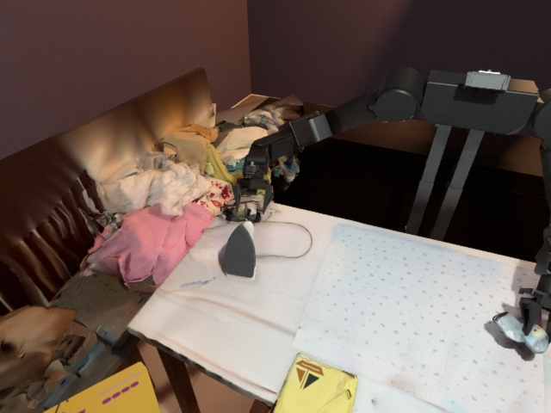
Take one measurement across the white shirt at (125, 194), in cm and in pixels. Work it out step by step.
True size ≈ 44.6 cm
Opposite edges: (90, 224), (166, 160)
Size in pixels = √((166 - 90)² + (224 - 160)²) = 99 px
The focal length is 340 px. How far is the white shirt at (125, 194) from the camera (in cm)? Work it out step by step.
Depth = focal length × true size / size in pixels = 340 × 44.6 / 99 = 153.2 cm
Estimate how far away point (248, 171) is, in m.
1.003
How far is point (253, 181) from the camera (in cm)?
106.3
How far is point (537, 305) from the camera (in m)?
0.754
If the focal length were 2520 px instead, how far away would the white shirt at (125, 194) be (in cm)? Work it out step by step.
Depth = focal length × true size / size in pixels = 2520 × 44.6 / 99 = 1135.3 cm
